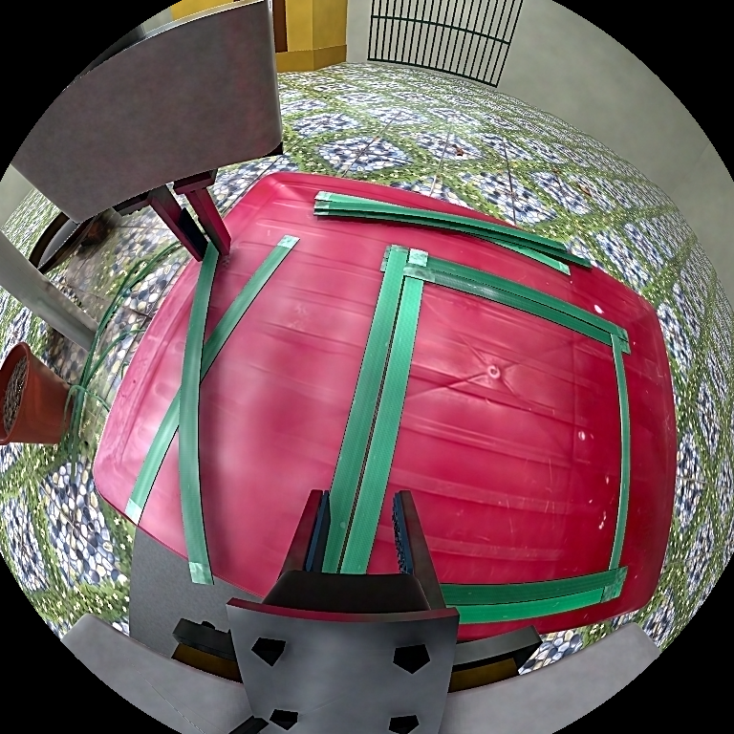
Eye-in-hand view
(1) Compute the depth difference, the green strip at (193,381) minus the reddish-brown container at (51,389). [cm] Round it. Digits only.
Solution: -31
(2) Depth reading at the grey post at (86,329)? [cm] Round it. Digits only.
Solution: 60
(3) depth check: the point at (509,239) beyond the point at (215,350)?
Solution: yes
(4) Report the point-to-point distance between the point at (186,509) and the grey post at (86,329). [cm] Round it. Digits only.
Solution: 97
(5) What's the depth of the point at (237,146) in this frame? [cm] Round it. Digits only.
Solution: 10
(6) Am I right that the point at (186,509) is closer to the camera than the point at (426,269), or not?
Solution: yes
